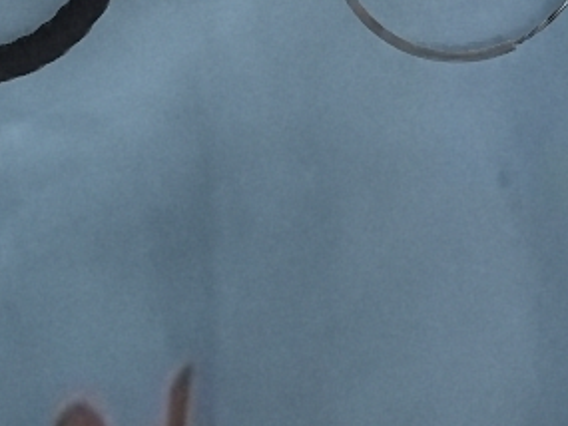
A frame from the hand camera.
In this picture, how far from the camera is the surface at (429,16), in cm? Roughly is fine. 22 centimetres
How far into the scene is the surface at (210,200), counting from the camera, in cm? Roughly is fine. 23 centimetres
Measure the straight-line distance from the surface at (309,225) to the surface at (463,40). I need it in cm. Roughly is fine. 4 centimetres
Tell me the distance from the viewpoint to the surface at (365,96). I need it in cm. Roughly is fine. 22 centimetres
Not the pixel distance, the real one: how far is the surface at (210,200) from the surface at (349,281), in cm? Roughly is fine. 3 centimetres
